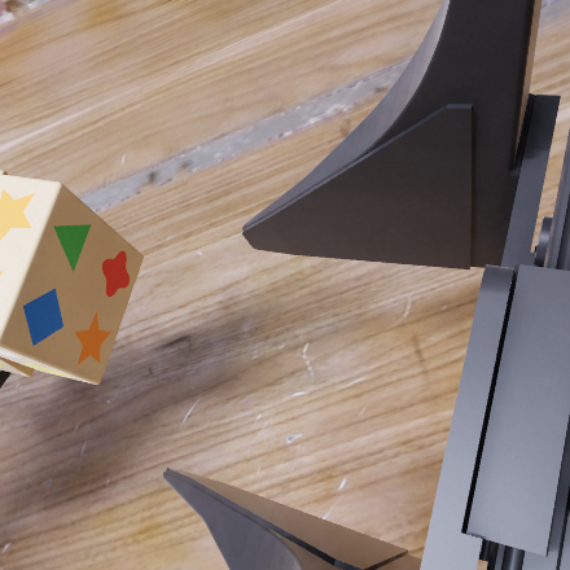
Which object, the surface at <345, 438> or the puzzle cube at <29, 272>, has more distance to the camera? The surface at <345, 438>.
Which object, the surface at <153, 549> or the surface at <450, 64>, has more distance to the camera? The surface at <153, 549>.
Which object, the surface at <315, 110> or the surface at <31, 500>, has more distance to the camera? The surface at <315, 110>.
